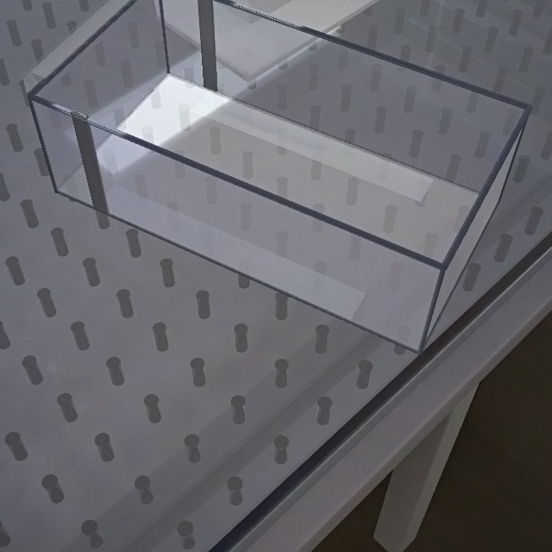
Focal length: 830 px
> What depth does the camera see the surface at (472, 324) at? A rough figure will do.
approximately 0.41 m
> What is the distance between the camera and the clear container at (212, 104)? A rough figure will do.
approximately 0.44 m
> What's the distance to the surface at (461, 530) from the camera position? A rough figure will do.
approximately 1.09 m
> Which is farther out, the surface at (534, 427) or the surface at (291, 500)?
the surface at (534, 427)
